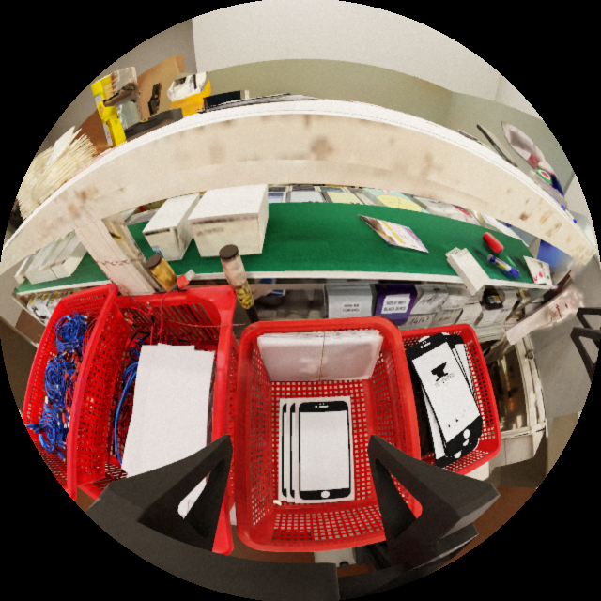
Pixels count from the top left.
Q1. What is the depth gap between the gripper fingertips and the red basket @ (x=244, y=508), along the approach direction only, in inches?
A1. 0.8 in forward.

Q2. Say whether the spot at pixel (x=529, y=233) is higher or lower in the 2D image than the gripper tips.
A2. In the 2D image, the spot at pixel (x=529, y=233) appears higher than the gripper tips.

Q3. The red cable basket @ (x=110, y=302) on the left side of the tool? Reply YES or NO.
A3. YES

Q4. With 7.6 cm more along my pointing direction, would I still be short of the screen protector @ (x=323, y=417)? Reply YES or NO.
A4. YES

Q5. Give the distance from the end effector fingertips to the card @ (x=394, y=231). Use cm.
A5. The card @ (x=394, y=231) is 32.0 cm away.

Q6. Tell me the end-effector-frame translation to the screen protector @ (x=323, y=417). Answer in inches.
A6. Go 1.3 in to the right, 4.1 in down and 5.9 in forward.

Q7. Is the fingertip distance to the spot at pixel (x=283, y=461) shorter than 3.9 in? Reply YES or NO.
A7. NO

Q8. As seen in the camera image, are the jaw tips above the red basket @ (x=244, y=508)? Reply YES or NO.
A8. YES.

